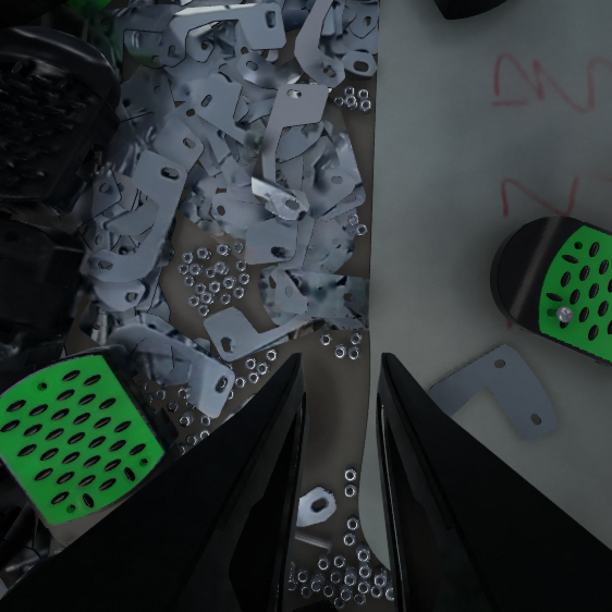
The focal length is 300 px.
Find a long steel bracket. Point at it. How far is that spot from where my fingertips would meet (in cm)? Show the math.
Where the fingertips would meet: at (340, 371), depth ≈ 9.8 cm
Long steel bracket: at (313, 513), depth ≈ 17.6 cm
Forward = object depth - fingertip depth = 17.6 - 9.8 = 7.8 cm
Right of the fingertips ≈ -1.8 cm
Down from the fingertips ≈ 11.2 cm
Total distance = √(forward² + right² + down²) = √(7.8² + (-1.8)² + 11.2²) = 13.8 cm
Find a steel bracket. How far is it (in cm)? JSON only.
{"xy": [144, 175], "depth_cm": 18.4}
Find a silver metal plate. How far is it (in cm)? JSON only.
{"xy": [313, 95], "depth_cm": 17.9}
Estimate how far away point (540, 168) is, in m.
0.181
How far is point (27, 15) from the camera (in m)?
0.186
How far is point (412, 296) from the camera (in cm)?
18.1
